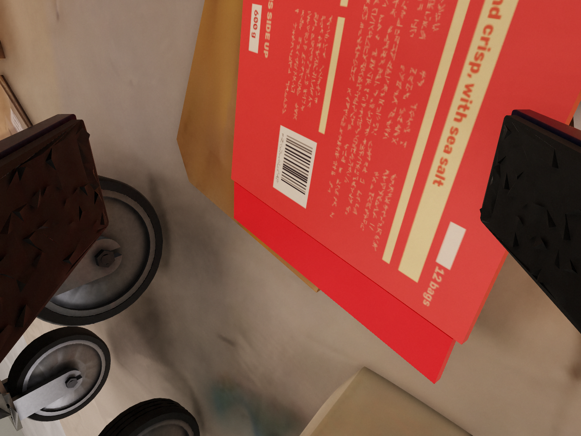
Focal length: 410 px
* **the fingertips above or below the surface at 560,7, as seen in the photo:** below
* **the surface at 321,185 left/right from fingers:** right 2.1 cm
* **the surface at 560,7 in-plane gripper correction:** right 9.9 cm, up 3.2 cm
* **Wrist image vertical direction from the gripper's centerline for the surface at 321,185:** down
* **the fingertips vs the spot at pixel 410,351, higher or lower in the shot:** higher
